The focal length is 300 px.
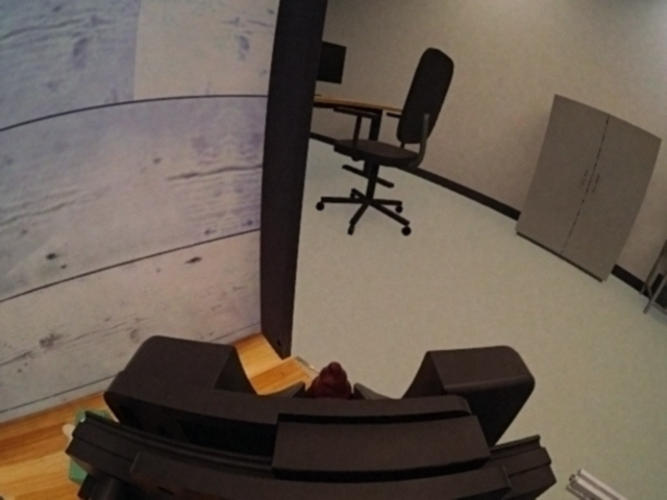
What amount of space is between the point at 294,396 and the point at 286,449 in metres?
0.085

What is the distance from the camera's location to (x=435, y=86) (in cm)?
140.9

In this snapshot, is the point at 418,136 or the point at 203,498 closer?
the point at 203,498

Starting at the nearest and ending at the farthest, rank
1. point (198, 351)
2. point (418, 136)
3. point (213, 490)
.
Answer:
1. point (213, 490)
2. point (198, 351)
3. point (418, 136)

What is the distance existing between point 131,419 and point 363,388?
0.107 m

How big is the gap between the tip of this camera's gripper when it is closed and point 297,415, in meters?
0.125

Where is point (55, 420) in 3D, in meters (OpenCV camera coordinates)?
(-0.244, 0.150, 0.151)

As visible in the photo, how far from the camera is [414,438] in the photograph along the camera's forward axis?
0.034 meters

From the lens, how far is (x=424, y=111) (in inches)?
58.39

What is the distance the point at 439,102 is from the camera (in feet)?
5.116

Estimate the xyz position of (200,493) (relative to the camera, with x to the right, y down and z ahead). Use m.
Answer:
(-0.015, 0.028, 0.024)

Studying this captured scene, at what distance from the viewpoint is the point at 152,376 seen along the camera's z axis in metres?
0.040

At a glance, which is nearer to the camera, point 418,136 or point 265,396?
point 265,396

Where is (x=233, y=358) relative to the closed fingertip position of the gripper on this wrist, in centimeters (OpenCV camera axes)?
(-1.5, -5.5, -10.1)

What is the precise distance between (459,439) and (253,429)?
0.093 ft

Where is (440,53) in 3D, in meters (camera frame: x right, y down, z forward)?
(0.549, -1.009, 1.244)

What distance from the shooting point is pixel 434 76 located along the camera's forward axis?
1334 millimetres

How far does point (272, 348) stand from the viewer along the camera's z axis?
28.6cm

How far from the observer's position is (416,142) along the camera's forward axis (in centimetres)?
161.9

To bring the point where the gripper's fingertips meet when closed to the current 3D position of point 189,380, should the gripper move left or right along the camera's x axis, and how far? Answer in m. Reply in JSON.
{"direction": "left", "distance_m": 0.020}

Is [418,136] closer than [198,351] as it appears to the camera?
No

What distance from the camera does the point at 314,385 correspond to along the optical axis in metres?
0.141

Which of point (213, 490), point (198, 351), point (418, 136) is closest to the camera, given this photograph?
point (213, 490)

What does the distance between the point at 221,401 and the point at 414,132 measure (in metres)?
1.699

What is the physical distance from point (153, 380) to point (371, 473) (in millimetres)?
35

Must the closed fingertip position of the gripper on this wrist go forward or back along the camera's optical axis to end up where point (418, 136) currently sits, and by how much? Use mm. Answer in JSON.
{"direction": "forward", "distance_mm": 1451}

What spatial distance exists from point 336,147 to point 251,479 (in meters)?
1.780
